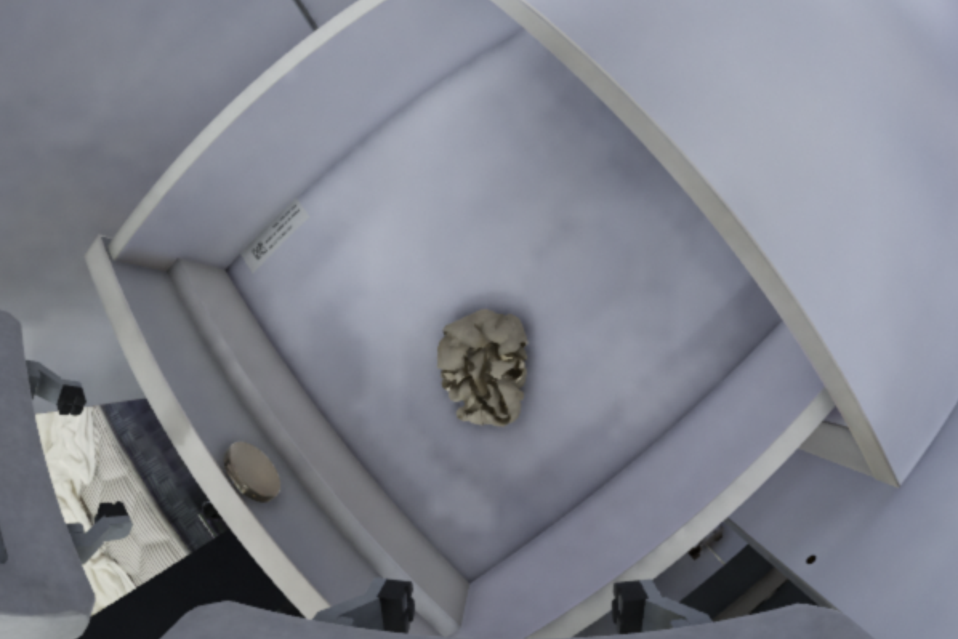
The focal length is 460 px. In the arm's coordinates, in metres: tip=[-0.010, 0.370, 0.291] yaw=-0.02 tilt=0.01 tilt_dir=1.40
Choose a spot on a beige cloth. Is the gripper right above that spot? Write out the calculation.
Beige cloth: pixel (479, 365)
Spot straight below the gripper: (515, 465)
Offset right in the image ≈ -0.027 m
Offset up in the image ≈ 0.082 m
Image right, in the arm's axes = (cos(yaw), sin(yaw)) = (cos(-0.02), sin(-0.02)) = (1.000, -0.020)
Image up, in the arm's axes = (-sin(yaw), cos(yaw)) = (0.020, 1.000)
Move = offset right × image right + offset up × image up = -0.027 × (1.000, -0.020) + 0.082 × (0.020, 1.000) = (-0.025, 0.083) m
Goal = tip + move = (-0.010, 0.370) + (-0.025, 0.083) = (-0.035, 0.453) m
Distance to move = √((-0.025)² + 0.083²) = 0.087 m
Lined up (within 0.02 m)? 0.087 ≥ 0.02, so no
